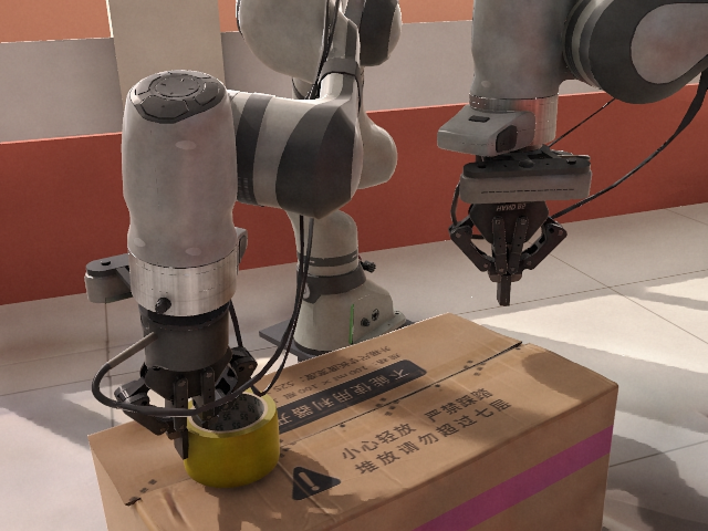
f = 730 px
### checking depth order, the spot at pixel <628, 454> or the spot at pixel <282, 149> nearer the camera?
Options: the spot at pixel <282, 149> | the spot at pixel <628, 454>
the spot at pixel <282, 149>

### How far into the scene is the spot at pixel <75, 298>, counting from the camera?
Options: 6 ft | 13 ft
6 ft

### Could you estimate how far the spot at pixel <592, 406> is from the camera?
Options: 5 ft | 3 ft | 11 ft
3 ft

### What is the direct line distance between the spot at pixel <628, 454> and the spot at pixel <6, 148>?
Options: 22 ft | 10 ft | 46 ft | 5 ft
5 ft

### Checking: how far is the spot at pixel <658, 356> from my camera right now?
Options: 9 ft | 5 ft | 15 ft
5 ft

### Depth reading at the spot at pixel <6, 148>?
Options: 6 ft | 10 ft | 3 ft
6 ft

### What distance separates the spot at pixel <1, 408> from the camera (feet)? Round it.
5 ft

